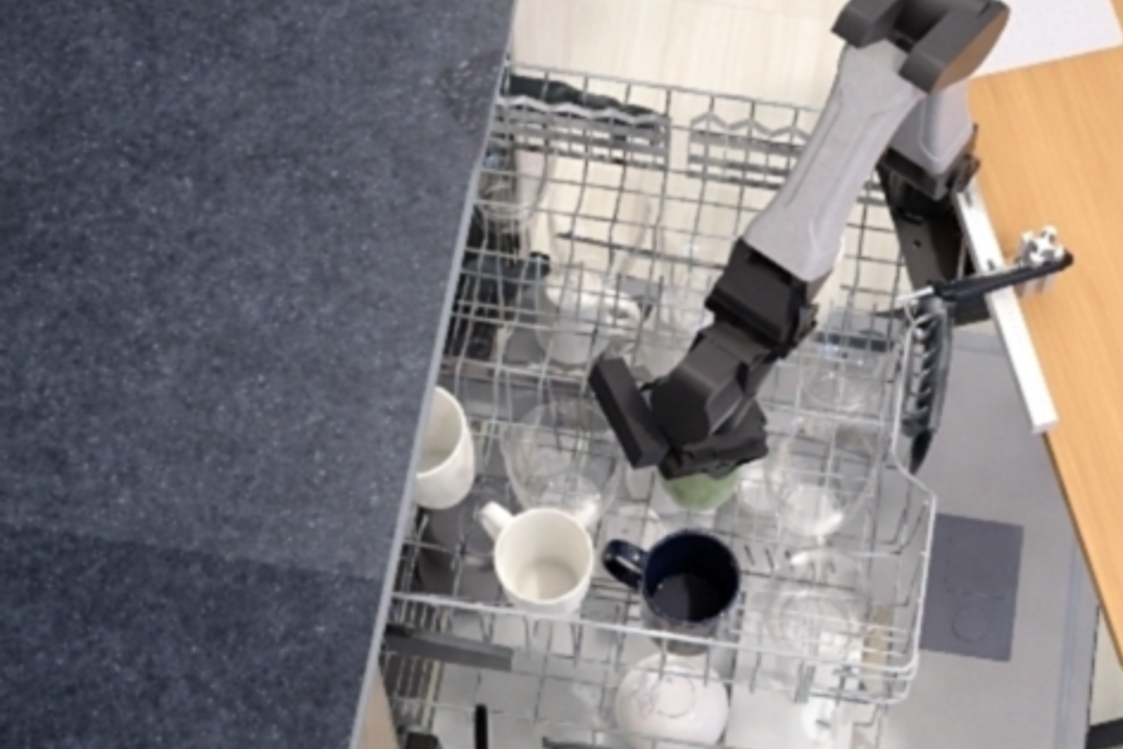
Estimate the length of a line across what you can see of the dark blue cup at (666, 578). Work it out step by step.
True size ~ 12.3 cm
Edges: (604, 568), (739, 591)
Size in the image = sqrt((739 - 604)**2 + (591 - 568)**2) = 137 px
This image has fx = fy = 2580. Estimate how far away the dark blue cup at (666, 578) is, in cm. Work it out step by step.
Distance from the camera = focal length * true size / size in the image = 2580 * 12.3 / 137 = 231.6 cm
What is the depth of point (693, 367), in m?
1.990
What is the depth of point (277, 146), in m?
2.121
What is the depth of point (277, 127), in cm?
212.8
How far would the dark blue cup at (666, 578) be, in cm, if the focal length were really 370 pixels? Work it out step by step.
Distance from the camera = focal length * true size / size in the image = 370 * 12.3 / 137 = 33.2 cm
